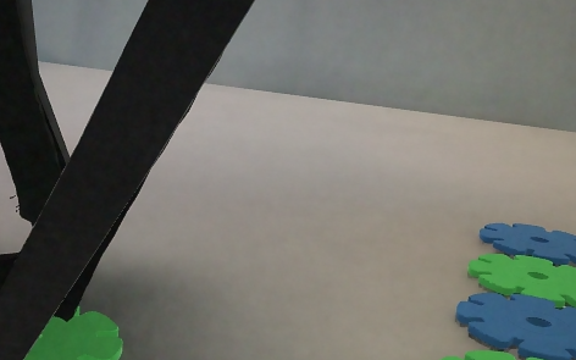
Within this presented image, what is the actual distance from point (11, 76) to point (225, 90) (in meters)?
0.372

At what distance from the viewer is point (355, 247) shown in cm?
21.4

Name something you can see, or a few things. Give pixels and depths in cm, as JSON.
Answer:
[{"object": "blue snowflake block", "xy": [563, 331], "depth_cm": 16.7}]

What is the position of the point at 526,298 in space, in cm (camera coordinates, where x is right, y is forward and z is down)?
(5.4, 18.4, 2.7)

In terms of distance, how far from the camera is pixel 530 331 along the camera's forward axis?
0.165 meters

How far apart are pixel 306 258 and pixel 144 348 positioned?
6.9cm

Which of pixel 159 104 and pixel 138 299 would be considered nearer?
pixel 159 104

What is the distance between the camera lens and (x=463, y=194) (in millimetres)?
293

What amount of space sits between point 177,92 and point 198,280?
0.094 m

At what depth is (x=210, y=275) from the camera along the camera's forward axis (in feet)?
0.590

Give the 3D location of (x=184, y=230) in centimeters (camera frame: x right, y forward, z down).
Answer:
(-2.8, 21.1, 1.4)

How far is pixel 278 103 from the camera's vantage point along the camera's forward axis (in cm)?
48.5

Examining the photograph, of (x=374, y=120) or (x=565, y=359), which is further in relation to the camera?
(x=374, y=120)

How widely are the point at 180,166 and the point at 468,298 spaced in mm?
132

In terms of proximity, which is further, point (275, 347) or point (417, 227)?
point (417, 227)

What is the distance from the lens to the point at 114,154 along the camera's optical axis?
3.65 inches

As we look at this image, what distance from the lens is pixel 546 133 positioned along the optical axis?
47.8cm

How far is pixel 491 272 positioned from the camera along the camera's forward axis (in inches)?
7.86
